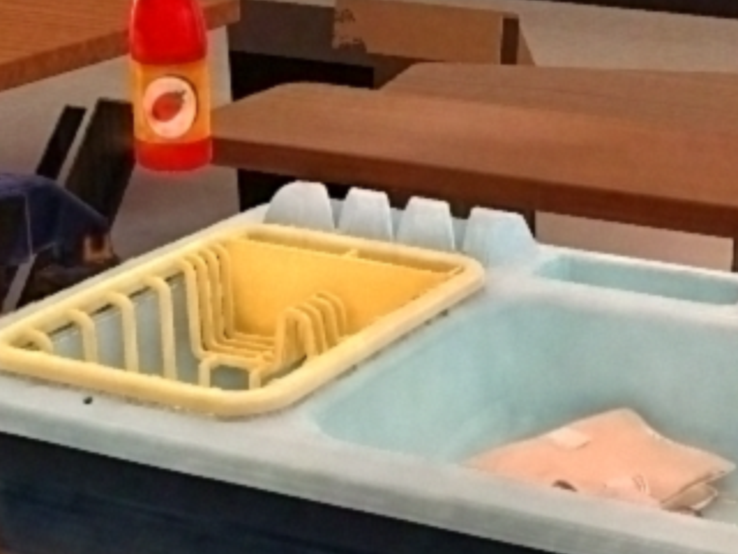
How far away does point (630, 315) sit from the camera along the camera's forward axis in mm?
791

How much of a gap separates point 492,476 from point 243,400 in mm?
102

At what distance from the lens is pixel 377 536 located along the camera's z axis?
656 mm

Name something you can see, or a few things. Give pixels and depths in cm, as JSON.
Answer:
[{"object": "red ketchup bottle", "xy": [171, 114], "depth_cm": 83.7}, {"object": "dish rack", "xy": [337, 317], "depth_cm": 83.2}]

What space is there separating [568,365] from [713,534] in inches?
8.85

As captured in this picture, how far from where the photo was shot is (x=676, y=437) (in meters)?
0.78

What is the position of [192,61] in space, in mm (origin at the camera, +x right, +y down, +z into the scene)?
(-74, -91, 832)

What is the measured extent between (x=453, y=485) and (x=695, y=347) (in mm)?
188

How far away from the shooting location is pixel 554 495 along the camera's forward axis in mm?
618

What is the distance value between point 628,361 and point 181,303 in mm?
196

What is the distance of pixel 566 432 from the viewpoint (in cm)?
75.4

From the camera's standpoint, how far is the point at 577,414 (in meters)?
0.81

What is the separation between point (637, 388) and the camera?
79.1 centimetres

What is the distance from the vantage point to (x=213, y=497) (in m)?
0.69

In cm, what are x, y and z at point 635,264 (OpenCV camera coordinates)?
(11.8, -0.6, 84.7)
